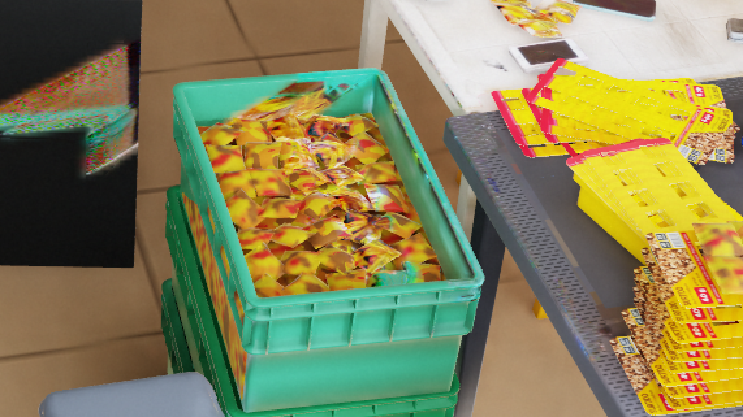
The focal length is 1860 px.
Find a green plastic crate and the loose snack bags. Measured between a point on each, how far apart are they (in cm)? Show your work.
Green plastic crate: at (294, 373), depth: about 300.1 cm
Loose snack bags: at (299, 153), depth: about 330.2 cm
Difference in the image plane: about 32.6 cm
Depth difference = 330.2 - 300.1 = 30.1 cm
Straight-line distance = sqrt(difference in the image plane^2 + depth difference^2) = sqrt(32.6^2 + 30.1^2) = 44.4 cm
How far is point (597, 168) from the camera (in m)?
3.054
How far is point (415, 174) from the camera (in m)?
3.240
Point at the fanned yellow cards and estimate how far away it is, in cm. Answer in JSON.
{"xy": [557, 130], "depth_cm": 326.1}
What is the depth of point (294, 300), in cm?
289.5
